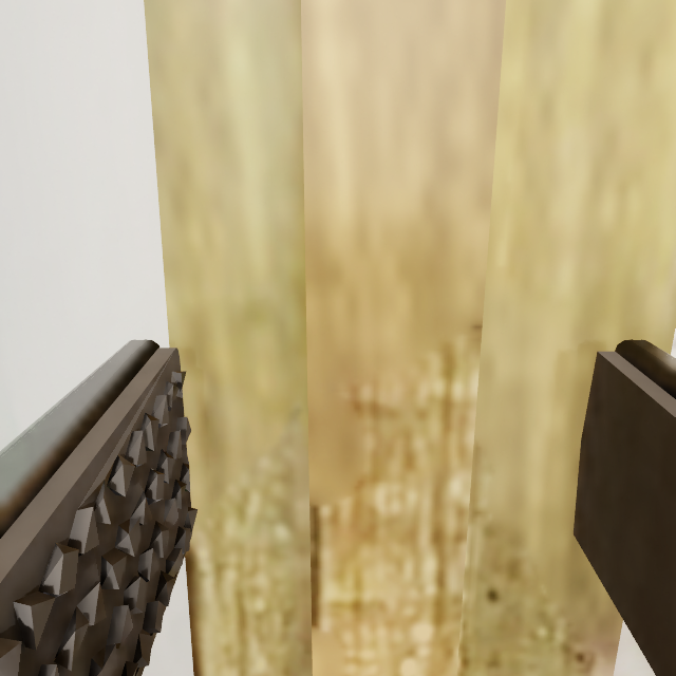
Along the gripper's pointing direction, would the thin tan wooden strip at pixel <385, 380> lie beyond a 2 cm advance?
No.
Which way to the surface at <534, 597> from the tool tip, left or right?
Right.
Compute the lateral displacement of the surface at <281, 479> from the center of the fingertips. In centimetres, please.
Left: 1.4 cm.
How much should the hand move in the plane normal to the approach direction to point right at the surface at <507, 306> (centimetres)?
Right: 1.6 cm / up: 1.4 cm.
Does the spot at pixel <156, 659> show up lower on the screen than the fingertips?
Yes.
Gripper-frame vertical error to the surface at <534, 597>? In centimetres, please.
Down: 3.2 cm.
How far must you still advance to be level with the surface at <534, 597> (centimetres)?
1.1 cm.
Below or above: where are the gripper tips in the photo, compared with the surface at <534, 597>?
Above.
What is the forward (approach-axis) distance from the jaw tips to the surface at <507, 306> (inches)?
0.4 in.
